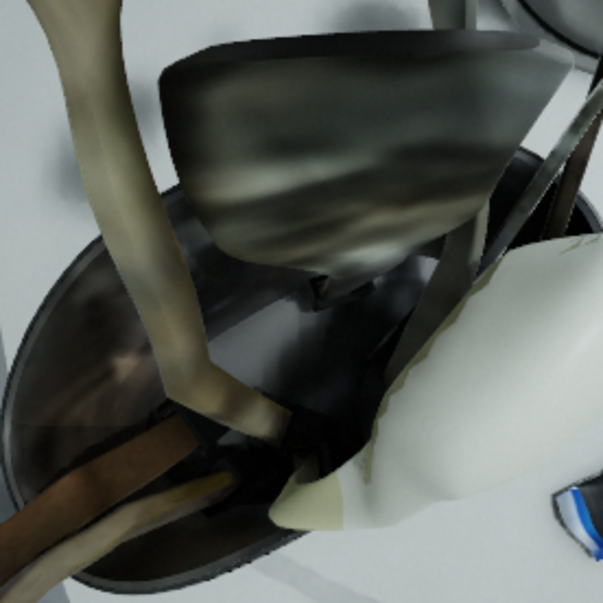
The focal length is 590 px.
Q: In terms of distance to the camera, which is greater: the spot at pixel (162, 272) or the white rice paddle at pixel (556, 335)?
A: spot at pixel (162, 272)
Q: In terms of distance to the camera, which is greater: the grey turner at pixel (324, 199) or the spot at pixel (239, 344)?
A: spot at pixel (239, 344)
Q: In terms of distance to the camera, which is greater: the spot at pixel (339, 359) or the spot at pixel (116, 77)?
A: spot at pixel (339, 359)
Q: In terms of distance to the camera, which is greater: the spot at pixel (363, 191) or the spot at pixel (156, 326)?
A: spot at pixel (156, 326)
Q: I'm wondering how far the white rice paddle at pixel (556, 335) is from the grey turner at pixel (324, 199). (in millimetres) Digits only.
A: 64
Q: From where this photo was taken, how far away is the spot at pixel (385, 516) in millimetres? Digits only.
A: 144
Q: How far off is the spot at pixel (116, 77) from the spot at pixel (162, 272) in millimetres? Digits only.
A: 55
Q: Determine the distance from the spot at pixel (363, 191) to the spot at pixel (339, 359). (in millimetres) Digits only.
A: 177
